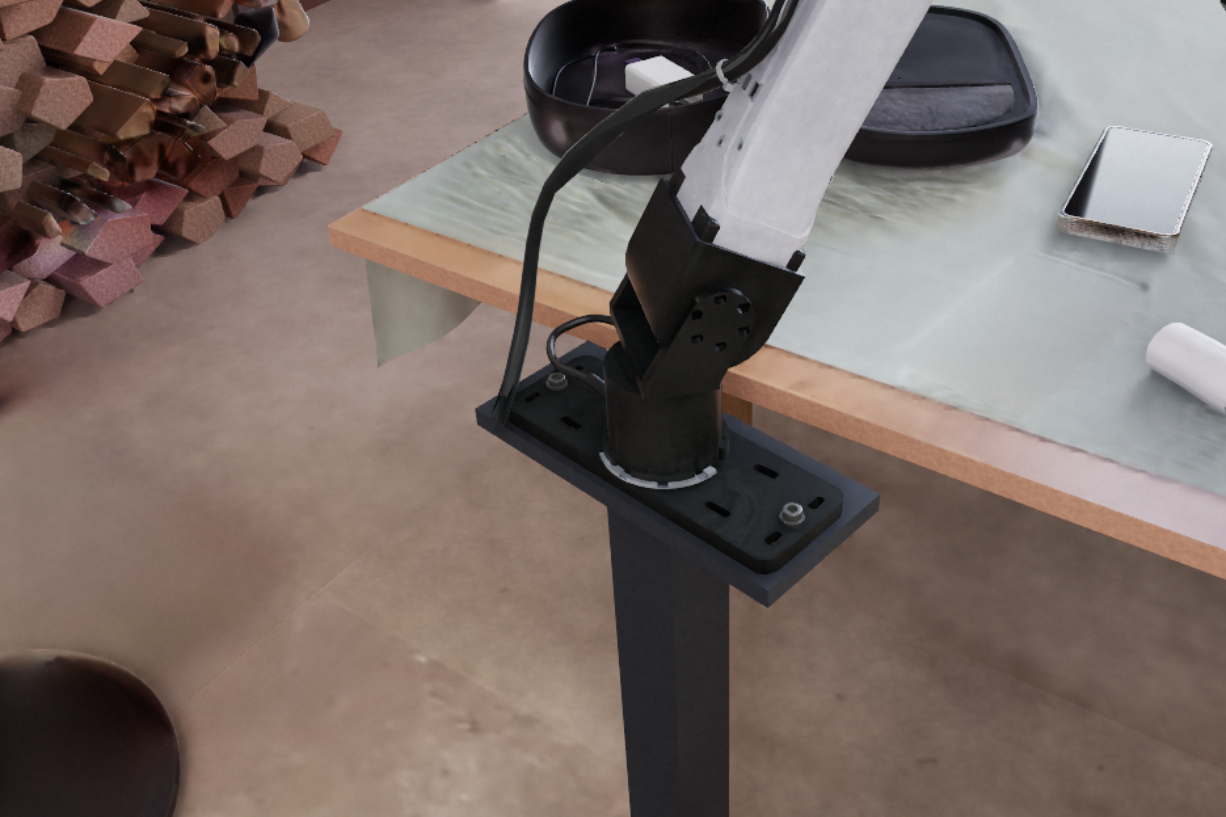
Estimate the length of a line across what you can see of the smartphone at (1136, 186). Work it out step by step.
True span ~ 8.1 cm
Opposite edges: (1079, 175), (1194, 198)
Apparent span = sqrt((1194 - 1079)**2 + (198 - 175)**2) = 117 px
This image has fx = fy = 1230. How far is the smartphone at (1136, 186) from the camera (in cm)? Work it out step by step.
Distance = focal length * true span / apparent span = 1230 * 8.1 / 117 = 85.2 cm
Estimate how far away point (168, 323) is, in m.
1.78
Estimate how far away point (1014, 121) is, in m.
0.94
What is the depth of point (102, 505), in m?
1.46
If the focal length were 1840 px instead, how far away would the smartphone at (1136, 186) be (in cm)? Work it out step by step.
Distance = focal length * true span / apparent span = 1840 * 8.1 / 117 = 127.4 cm
